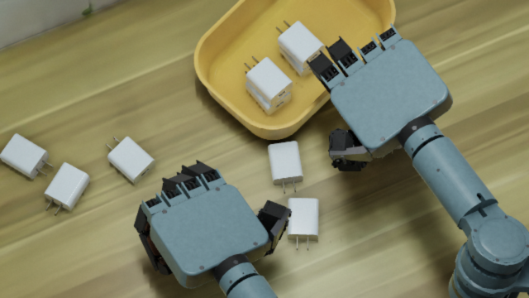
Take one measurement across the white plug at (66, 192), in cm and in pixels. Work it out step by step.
True size ≈ 3.7 cm
Endpoints: (51, 182), (77, 199)
Apparent size = √((77 − 51)² + (199 − 182)²) = 31 px
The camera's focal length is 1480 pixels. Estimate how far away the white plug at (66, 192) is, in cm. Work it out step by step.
Distance = focal length × true size / apparent size = 1480 × 3.7 / 31 = 176.6 cm
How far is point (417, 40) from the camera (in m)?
1.854
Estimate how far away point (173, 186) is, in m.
1.674
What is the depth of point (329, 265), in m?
1.750
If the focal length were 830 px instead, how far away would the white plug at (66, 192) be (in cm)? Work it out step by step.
Distance = focal length × true size / apparent size = 830 × 3.7 / 31 = 99.1 cm
